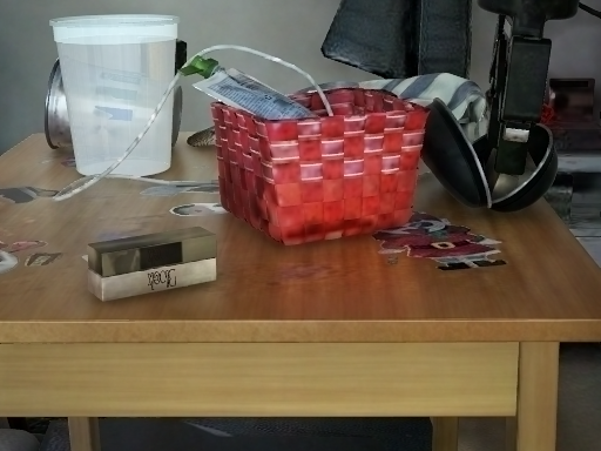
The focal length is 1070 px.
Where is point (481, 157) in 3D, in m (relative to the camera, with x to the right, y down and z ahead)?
(0.160, -0.060, 0.943)

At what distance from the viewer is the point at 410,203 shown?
782mm

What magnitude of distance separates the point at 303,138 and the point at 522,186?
179mm

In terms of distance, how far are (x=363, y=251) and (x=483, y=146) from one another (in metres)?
0.265

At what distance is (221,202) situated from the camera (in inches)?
32.88

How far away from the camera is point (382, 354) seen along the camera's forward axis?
656 millimetres

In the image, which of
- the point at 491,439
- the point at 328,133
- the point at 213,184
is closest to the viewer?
the point at 328,133

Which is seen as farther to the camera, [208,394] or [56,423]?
[56,423]

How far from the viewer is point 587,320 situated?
0.593 metres

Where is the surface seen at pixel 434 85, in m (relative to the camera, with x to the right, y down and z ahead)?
(0.136, -0.142, 1.081)

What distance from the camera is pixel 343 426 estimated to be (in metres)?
1.673

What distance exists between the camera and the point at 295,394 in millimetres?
665

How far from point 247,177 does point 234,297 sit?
0.507 feet

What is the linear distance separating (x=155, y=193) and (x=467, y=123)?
0.335 meters

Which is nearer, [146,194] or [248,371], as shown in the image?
[248,371]

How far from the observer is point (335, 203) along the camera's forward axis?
29.33 inches

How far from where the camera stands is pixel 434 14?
9.075ft
